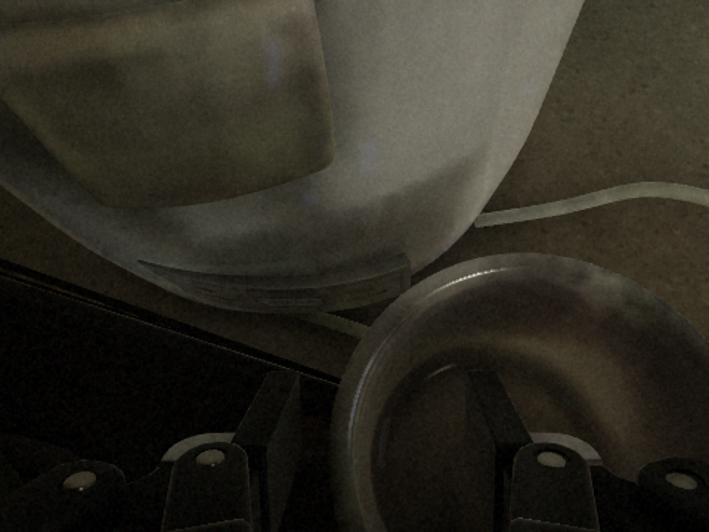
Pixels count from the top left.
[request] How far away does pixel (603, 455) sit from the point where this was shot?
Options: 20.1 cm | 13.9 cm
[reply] 20.1 cm
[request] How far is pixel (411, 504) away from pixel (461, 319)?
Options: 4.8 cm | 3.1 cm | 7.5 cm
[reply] 7.5 cm
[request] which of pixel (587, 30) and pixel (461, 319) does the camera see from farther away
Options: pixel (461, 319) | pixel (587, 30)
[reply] pixel (587, 30)
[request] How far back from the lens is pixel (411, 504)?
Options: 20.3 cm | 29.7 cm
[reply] 20.3 cm
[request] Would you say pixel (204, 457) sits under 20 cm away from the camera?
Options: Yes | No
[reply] Yes
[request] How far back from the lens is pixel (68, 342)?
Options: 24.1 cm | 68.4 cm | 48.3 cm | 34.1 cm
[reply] 24.1 cm
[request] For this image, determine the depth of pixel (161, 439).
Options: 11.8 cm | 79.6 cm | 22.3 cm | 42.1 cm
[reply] 22.3 cm
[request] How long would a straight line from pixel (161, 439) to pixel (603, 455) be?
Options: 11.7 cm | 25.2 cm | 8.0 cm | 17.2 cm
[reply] 17.2 cm
